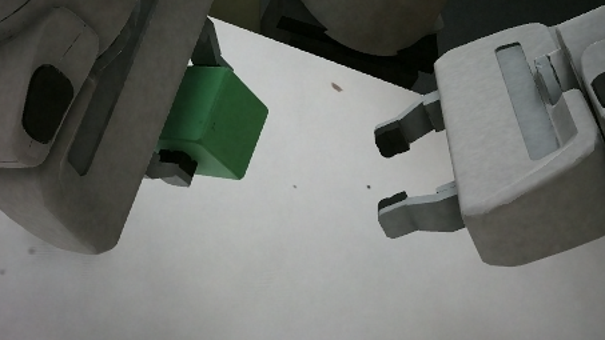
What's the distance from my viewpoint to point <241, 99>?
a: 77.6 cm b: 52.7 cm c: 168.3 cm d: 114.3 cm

b

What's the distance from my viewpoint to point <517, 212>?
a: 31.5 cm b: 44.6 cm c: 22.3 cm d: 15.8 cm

b

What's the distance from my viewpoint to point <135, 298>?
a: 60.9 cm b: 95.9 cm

a

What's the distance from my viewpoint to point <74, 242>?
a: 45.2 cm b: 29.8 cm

a

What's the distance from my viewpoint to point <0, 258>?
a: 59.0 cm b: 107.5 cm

a

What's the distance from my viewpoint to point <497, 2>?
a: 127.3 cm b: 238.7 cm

b

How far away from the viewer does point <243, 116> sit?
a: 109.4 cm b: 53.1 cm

b

